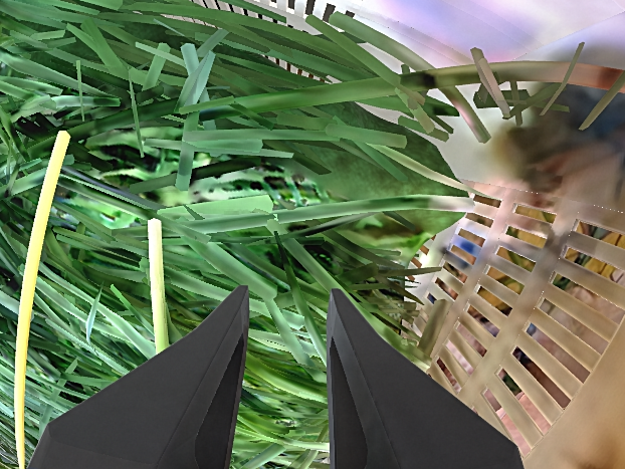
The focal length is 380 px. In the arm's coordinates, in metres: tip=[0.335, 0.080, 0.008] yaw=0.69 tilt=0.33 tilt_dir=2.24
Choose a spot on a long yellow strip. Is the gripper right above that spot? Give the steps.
Long yellow strip: pixel (49, 187)
Spot straight below the gripper: (290, 243)
Gap right in the picture ≈ -0.099 m
Gap up in the picture ≈ 0.032 m
Picture right, in the arm's axes = (cos(yaw), sin(yaw)) = (cos(0.69), sin(0.69)) = (0.771, 0.637)
Picture up, in the arm's axes = (-sin(yaw), cos(yaw)) = (-0.637, 0.771)
Move = gap right * picture right + gap up * picture up = -0.099 * (0.771, 0.637) + 0.032 * (-0.637, 0.771) = (-0.097, -0.038) m
New position = tip + move = (0.335, 0.080) + (-0.097, -0.038) = (0.238, 0.042) m
Length of the move = sqrt((-0.097)^2 + (-0.038)^2) = 0.104 m
Lined up (within 0.02 m)? 0.104 >= 0.02, so no
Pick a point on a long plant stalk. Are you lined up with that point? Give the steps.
Long plant stalk: pixel (157, 255)
Spot straight below the gripper: (290, 243)
Gap right in the picture ≈ -0.050 m
Gap up in the picture ≈ 0.007 m (as if seen from straight overhead; perspective puts the point's pixel below the landing spot)
Picture right, in the arm's axes = (cos(yaw), sin(yaw)) = (cos(0.69), sin(0.69)) = (0.771, 0.637)
Picture up, in the arm's axes = (-sin(yaw), cos(yaw)) = (-0.637, 0.771)
Move = gap right * picture right + gap up * picture up = -0.050 * (0.771, 0.637) + 0.007 * (-0.637, 0.771) = (-0.043, -0.026) m
New position = tip + move = (0.335, 0.080) + (-0.043, -0.026) = (0.292, 0.054) m
Length of the move = sqrt((-0.043)^2 + (-0.026)^2) = 0.050 m
Lined up (within 0.02 m)? 0.050 >= 0.02, so no
